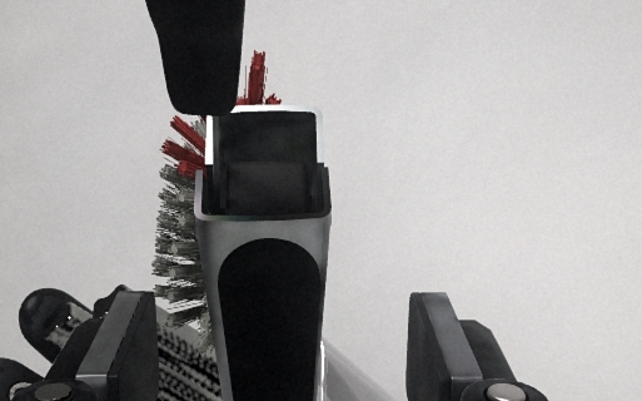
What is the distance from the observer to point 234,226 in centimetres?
10.1

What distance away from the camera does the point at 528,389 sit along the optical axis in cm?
11.6

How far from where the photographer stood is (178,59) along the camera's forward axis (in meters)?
0.08

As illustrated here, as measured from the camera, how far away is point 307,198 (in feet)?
0.36

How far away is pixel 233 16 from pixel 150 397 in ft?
0.31

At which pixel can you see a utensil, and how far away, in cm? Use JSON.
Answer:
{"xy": [185, 233], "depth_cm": 25.1}

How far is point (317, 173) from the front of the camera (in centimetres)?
10.8

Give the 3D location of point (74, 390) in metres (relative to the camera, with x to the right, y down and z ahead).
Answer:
(-0.034, 0.026, 0.113)

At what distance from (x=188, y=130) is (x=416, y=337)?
0.12m

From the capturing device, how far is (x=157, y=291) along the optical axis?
0.26 m

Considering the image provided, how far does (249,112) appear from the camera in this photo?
11.0 centimetres

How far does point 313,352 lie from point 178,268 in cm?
12.1

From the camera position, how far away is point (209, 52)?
0.08 metres

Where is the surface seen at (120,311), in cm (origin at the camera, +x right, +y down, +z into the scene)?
(-3.5, 1.9, 14.4)
